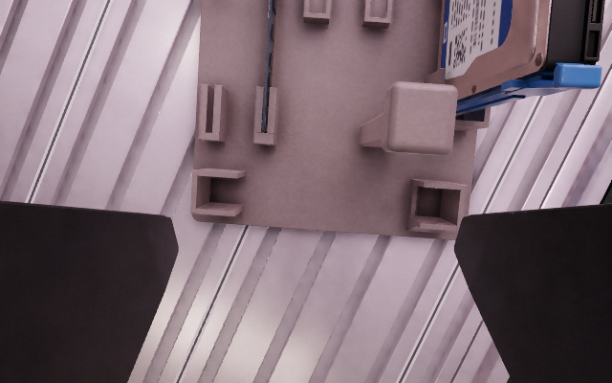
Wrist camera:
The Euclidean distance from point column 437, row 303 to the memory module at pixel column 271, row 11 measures 24.5 cm.
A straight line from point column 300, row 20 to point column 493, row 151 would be 17.3 cm long.
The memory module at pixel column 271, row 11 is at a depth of 27.6 cm.
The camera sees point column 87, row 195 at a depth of 32.4 cm.
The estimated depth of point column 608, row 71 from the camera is 31.3 cm.
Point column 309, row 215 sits 31.8 cm from the camera.
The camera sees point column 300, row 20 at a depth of 30.6 cm.
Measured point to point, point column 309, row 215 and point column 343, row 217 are 2.6 cm apart.
